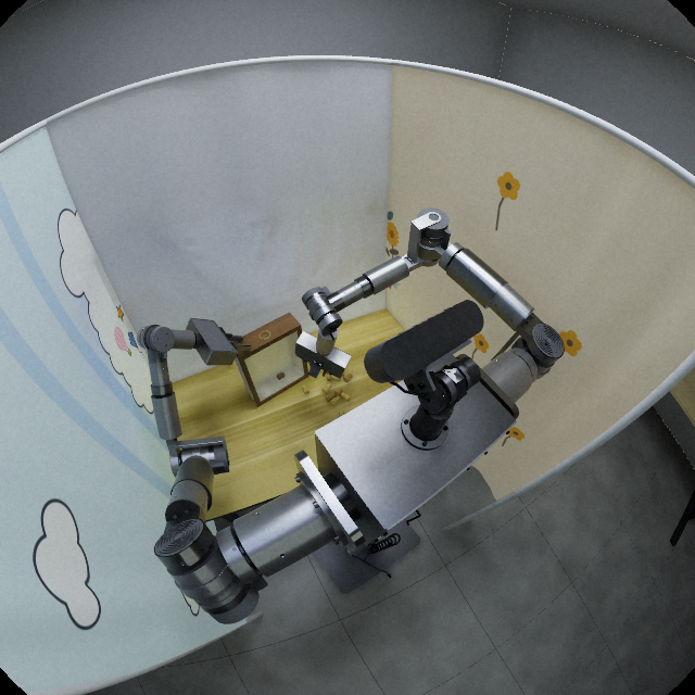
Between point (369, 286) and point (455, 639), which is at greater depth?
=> point (455, 639)
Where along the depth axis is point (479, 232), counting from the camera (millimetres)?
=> 754mm
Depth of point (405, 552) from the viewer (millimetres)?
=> 1388mm
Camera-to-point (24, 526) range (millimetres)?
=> 230mm
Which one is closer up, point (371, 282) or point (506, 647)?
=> point (371, 282)
